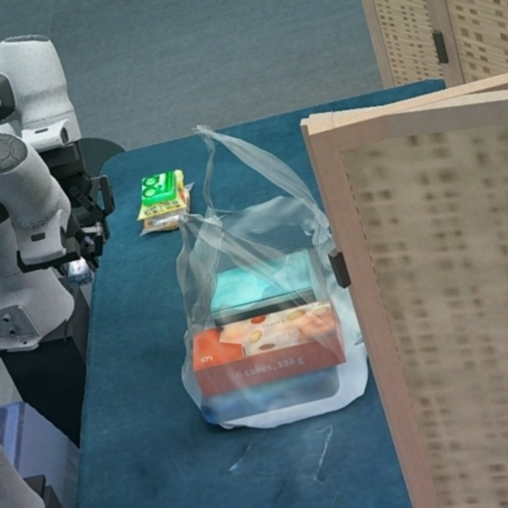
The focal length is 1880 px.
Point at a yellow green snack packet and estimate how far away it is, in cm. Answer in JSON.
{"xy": [180, 193], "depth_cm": 350.4}
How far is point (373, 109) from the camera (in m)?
1.923
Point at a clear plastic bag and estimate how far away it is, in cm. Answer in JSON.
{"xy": [227, 361], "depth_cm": 296.5}
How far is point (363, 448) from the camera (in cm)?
294.1
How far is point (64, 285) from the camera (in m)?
3.435
